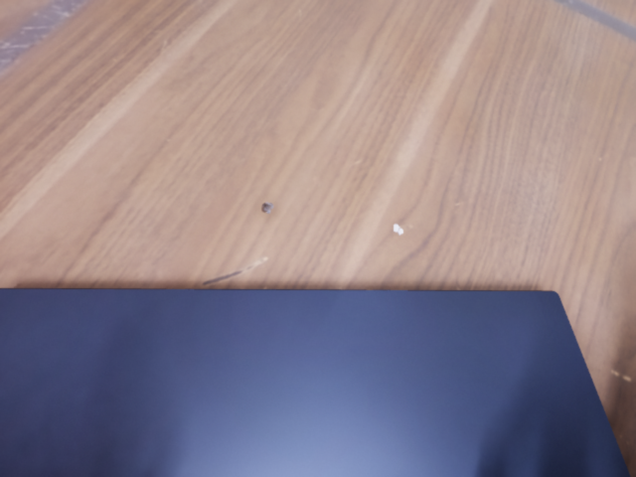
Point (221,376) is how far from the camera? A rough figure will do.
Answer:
approx. 15 cm
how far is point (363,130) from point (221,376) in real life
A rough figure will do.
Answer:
approx. 18 cm
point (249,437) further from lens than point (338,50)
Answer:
no
